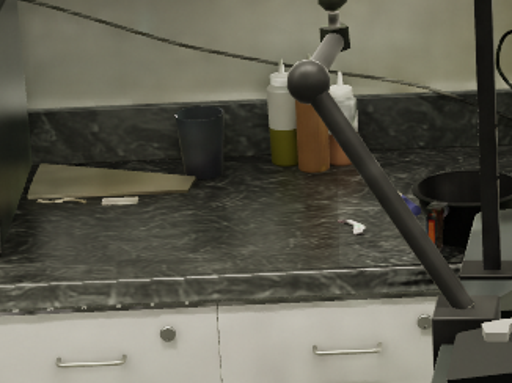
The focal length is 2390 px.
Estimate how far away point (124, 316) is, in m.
3.714
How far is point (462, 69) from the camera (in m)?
4.239
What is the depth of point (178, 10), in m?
4.177
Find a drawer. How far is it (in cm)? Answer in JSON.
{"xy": [3, 363], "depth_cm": 372.9}
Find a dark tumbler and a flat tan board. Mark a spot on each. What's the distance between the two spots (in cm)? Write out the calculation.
Dark tumbler: pixel (203, 121), depth ~ 408.7 cm
Flat tan board: pixel (55, 175), depth ~ 416.5 cm
Offset in the image plane ~ 27.9 cm
Depth offset = 416.5 - 408.7 = 7.8 cm
Total distance = sqrt(offset in the image plane**2 + depth offset**2) = sqrt(27.9**2 + 7.8**2) = 29.0 cm
